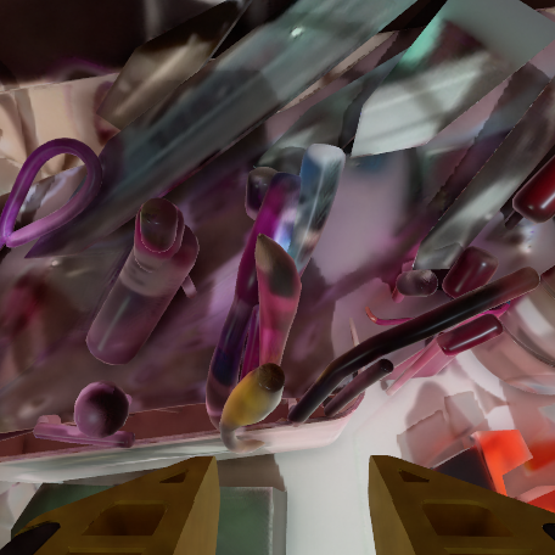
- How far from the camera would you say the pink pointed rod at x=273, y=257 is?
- 9.2 centimetres
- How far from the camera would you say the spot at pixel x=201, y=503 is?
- 7.3 centimetres
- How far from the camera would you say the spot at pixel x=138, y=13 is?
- 15.2 centimetres
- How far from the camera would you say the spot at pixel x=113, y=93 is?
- 16.8 centimetres
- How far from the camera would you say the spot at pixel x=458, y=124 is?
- 17.2 centimetres
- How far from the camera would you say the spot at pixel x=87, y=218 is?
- 16.5 centimetres
